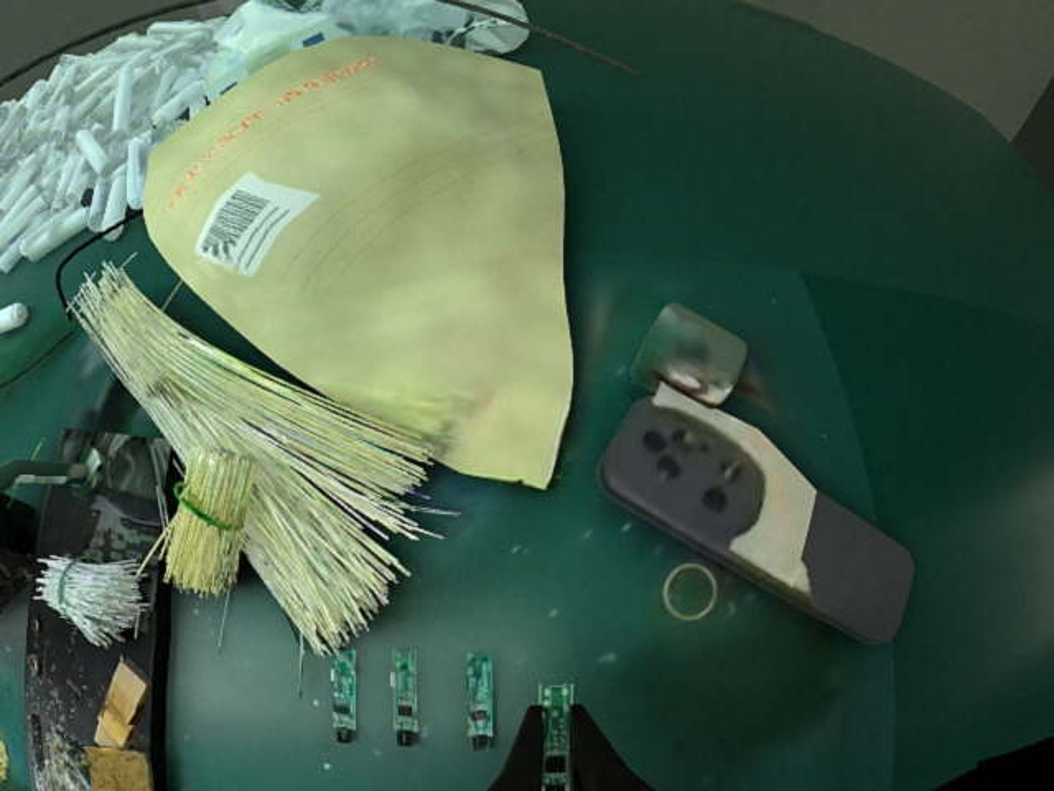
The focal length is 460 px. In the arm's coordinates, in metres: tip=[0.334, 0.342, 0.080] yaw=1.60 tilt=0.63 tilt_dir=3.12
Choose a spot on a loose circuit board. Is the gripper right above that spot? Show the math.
Loose circuit board: pixel (478, 714)
Spot straight below the gripper: (542, 691)
Error right in the image ≈ -0.022 m
Error up in the image ≈ -0.007 m
Image right, in the arm's axes = (cos(yaw), sin(yaw)) = (cos(1.60), sin(1.60)) = (-0.029, 1.000)
Image up, in the arm's axes = (-sin(yaw), cos(yaw)) = (-1.000, -0.029)
Move = error right × image right + error up × image up = -0.022 × (-0.029, 1.000) + (-0.007) × (-1.000, -0.029) = (0.008, -0.022) m
New position = tip + move = (0.334, 0.342) + (0.008, -0.022) = (0.342, 0.320) m
Distance to move = √(0.008² + (-0.022)²) = 0.023 m
Lined up (within 0.02 m)? 0.023 ≥ 0.02, so no
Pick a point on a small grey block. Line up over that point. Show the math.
Small grey block: pixel (699, 373)
Spot straight below the gripper: (542, 691)
Error right in the image ≈ 0.058 m
Error up in the image ≈ 0.113 m
Image right, in the arm's axes = (cos(yaw), sin(yaw)) = (cos(1.60), sin(1.60)) = (-0.029, 1.000)
Image up, in the arm's axes = (-sin(yaw), cos(yaw)) = (-1.000, -0.029)
Move = error right × image right + error up × image up = 0.058 × (-0.029, 1.000) + 0.113 × (-1.000, -0.029) = (-0.115, 0.055) m
New position = tip + move = (0.334, 0.342) + (-0.115, 0.055) = (0.219, 0.397) m
Distance to move = √((-0.115)² + 0.055²) = 0.127 m
Lined up to begin with (within 0.02 m)? 0.127 ≥ 0.02, so no
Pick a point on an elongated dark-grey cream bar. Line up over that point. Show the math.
Elongated dark-grey cream bar: pixel (855, 582)
Spot straight below the gripper: (542, 691)
Error right in the image ≈ 0.130 m
Error up in the image ≈ 0.028 m
Image right, in the arm's axes = (cos(yaw), sin(yaw)) = (cos(1.60), sin(1.60)) = (-0.029, 1.000)
Image up, in the arm's axes = (-sin(yaw), cos(yaw)) = (-1.000, -0.029)
Move = error right × image right + error up × image up = 0.130 × (-0.029, 1.000) + 0.028 × (-1.000, -0.029) = (-0.032, 0.129) m
New position = tip + move = (0.334, 0.342) + (-0.032, 0.129) = (0.302, 0.471) m
Distance to move = √((-0.032)² + 0.129²) = 0.133 m
Lined up to begin with (within 0.02 m)? 0.133 ≥ 0.02, so no
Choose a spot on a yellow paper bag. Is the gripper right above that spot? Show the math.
Yellow paper bag: pixel (379, 246)
Spot straight below the gripper: (542, 691)
Error right in the image ≈ -0.067 m
Error up in the image ≈ 0.164 m
Image right, in the arm's axes = (cos(yaw), sin(yaw)) = (cos(1.60), sin(1.60)) = (-0.029, 1.000)
Image up, in the arm's axes = (-sin(yaw), cos(yaw)) = (-1.000, -0.029)
Move = error right × image right + error up × image up = -0.067 × (-0.029, 1.000) + 0.164 × (-1.000, -0.029) = (-0.162, -0.072) m
New position = tip + move = (0.334, 0.342) + (-0.162, -0.072) = (0.172, 0.270) m
Distance to move = √((-0.162)² + (-0.072)²) = 0.177 m
Lined up (within 0.02 m)? 0.177 ≥ 0.02, so no
